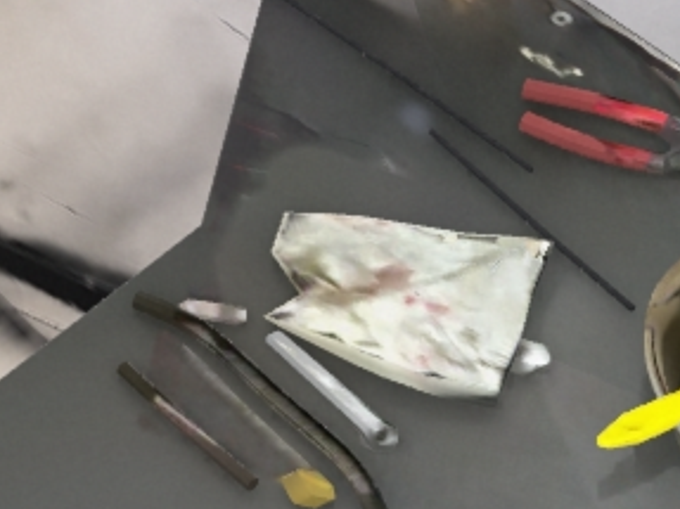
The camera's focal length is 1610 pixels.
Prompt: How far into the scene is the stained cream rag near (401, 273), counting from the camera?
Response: 39.9 inches.

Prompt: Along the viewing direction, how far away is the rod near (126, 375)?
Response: 40.2 inches.

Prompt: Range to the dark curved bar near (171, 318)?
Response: 40.9 inches.

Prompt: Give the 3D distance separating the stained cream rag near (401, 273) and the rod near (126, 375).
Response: 7.3 inches.

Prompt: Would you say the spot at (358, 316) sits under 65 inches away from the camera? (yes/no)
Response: Yes.

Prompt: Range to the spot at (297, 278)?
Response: 40.7 inches.

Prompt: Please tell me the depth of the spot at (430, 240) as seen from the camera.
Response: 40.5 inches.

